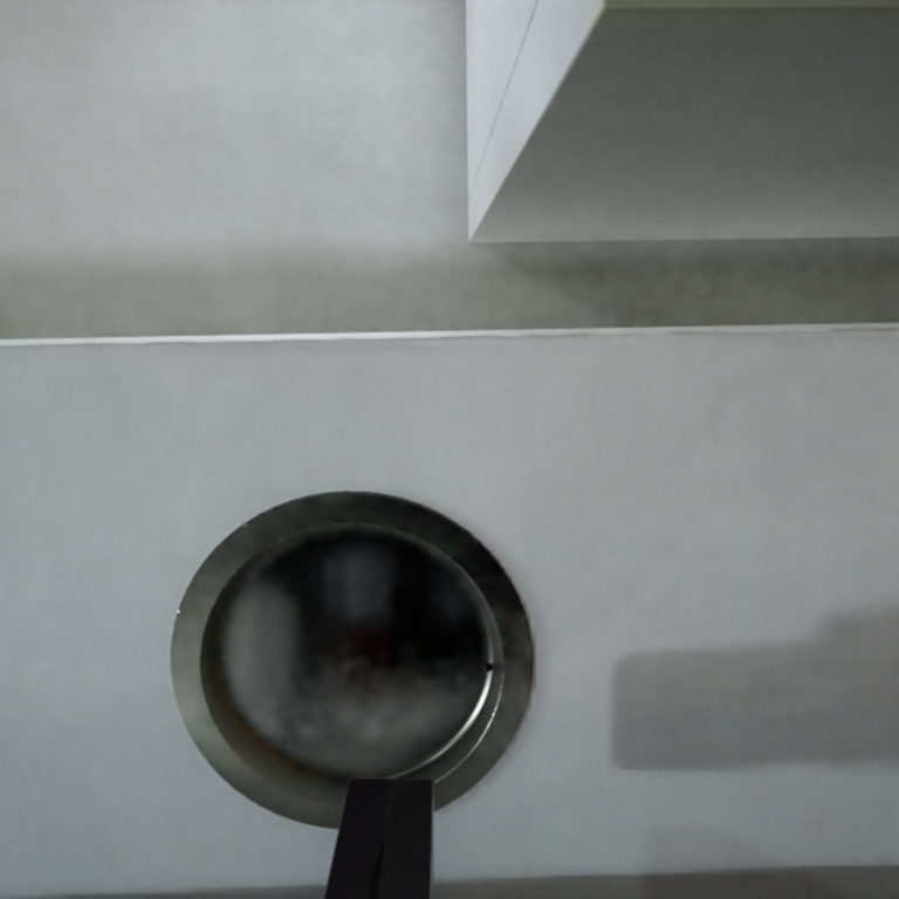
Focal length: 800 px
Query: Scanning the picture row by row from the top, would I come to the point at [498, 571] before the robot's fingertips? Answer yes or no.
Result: yes
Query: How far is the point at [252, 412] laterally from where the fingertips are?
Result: 2.4 centimetres left
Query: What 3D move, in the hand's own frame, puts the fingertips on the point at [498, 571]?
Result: 1.6 centimetres right, 2.8 centimetres up and 3.1 centimetres forward
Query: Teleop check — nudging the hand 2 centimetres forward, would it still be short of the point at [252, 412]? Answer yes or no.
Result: yes
